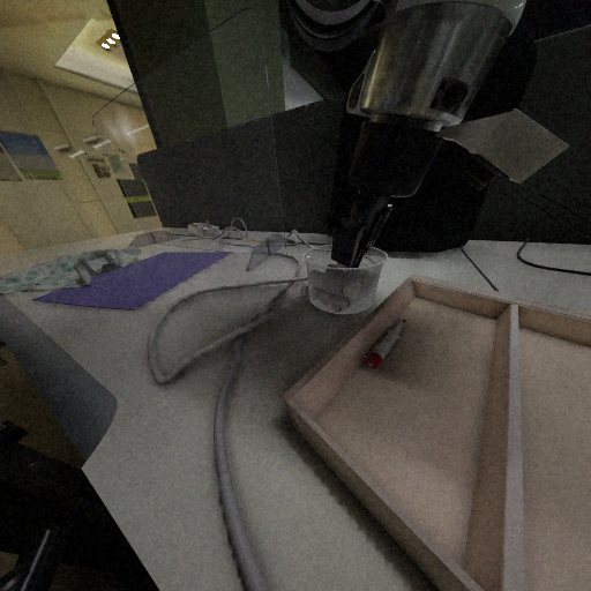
**Question:** I want to know how far the clear plastic cup near (328,283) is from the camera. (in centimeters) Tell me briefly.
**Answer:** Estimated at 23.3 centimetres.

**Question:** what is distance of the spot at pixel (191,291) to the camera
(in centimeters) Tell me briefly.
**Answer:** Approximately 35.1 centimetres.

**Question:** Work out how far the clear partition near (177,157) is from the camera's viewpoint. (in centimeters) Tell me briefly.
**Answer:** Roughly 48.1 centimetres from the viewpoint.

**Question:** Estimate the distance from the camera to the cloth near (65,271). (in centimeters) Tell me briefly.
**Answer:** It's 48.6 centimetres away.

